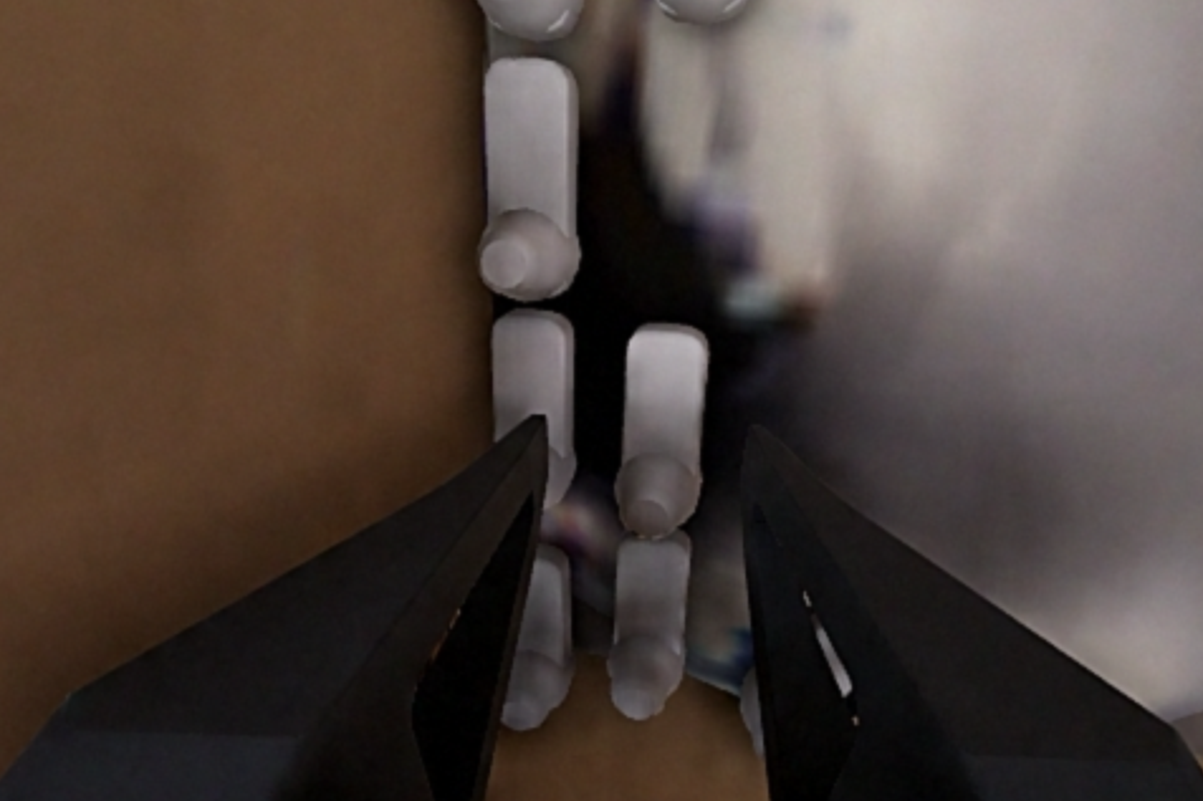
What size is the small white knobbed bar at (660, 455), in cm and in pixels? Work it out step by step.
True size ≈ 4.5 cm
Edge pixels: (653, 538), (673, 323)
Size in the image = √((673 - 653)² + (538 - 323)²) = 216 px
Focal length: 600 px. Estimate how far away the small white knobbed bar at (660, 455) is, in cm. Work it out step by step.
Distance = focal length · true size / size in the image = 600 · 4.5 / 216 = 12.5 cm
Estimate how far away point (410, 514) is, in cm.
7.1
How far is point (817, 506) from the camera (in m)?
0.080
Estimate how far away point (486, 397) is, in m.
0.148
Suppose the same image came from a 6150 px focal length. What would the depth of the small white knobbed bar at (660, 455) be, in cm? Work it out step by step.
Distance = focal length · true size / size in the image = 6150 · 4.5 / 216 = 128.1 cm
